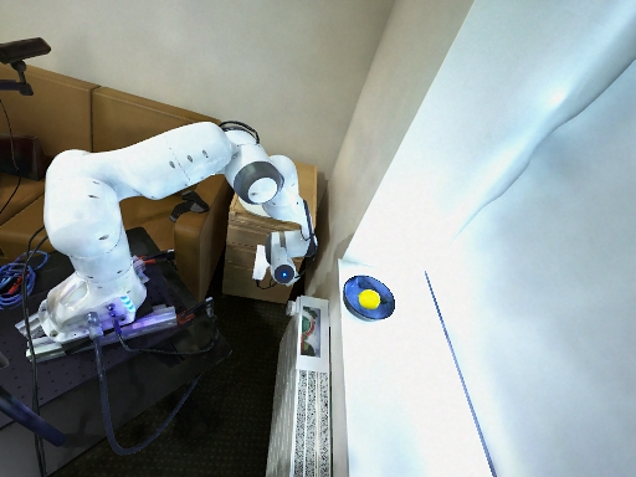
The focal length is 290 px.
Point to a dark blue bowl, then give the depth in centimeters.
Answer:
(363, 281), 106.2 centimeters

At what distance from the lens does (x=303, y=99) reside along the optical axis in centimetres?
151.3

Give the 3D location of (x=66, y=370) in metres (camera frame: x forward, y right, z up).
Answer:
(0.678, -0.592, -0.311)

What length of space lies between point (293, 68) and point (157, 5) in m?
0.629

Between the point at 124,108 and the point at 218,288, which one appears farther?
the point at 218,288

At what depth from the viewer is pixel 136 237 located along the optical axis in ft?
3.330

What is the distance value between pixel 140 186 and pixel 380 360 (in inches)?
31.38

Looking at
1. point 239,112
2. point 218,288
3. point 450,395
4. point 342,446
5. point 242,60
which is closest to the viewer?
point 342,446

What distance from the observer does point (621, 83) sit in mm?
671

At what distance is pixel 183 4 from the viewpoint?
4.097 ft

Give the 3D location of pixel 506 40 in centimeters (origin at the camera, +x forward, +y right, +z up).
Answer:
(65.8, 43.0, 45.2)

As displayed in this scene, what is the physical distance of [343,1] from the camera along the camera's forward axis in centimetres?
123.9

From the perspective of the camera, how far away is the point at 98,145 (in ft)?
4.867

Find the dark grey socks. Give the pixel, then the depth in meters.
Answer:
(191, 199), 1.264 meters

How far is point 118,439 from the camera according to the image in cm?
117.2

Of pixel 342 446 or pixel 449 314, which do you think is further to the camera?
pixel 449 314

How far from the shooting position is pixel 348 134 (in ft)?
5.119

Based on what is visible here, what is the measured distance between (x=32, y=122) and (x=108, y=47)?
53.0 centimetres

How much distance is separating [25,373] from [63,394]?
3.97 inches
